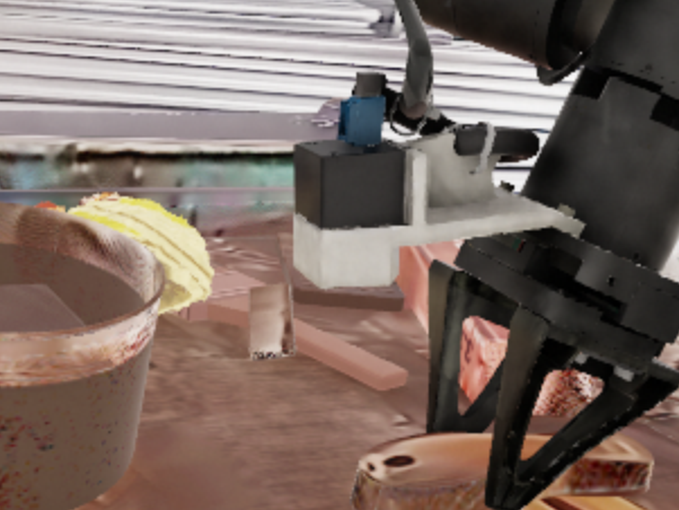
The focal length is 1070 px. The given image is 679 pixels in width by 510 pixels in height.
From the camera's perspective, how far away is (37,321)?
0.476 metres

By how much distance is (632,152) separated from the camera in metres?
0.373

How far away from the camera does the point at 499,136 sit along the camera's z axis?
14.63 inches

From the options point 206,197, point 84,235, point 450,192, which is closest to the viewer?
point 450,192

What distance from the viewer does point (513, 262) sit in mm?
380

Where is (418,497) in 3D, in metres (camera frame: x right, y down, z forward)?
(0.028, 0.087, 0.383)

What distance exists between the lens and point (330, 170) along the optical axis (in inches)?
13.54

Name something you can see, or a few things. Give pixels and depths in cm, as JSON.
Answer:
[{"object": "small rectangular bar", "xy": [274, 339], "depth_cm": 60.0}, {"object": "flat pinkish-brown strip", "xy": [334, 353], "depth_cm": 60.0}, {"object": "round open container", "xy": [14, 350], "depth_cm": 37.0}]

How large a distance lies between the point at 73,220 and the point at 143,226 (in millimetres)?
93

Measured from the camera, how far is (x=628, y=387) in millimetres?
381

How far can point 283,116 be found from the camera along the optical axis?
100.1 centimetres

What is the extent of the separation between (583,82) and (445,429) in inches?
5.56

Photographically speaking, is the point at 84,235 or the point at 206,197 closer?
the point at 84,235

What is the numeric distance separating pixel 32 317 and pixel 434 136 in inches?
8.51

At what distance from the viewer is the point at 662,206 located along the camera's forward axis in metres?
0.377

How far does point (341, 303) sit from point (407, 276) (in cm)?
6.2

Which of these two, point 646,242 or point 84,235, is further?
point 84,235

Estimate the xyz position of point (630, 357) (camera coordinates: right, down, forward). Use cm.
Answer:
(9.7, 3.5, 37.2)
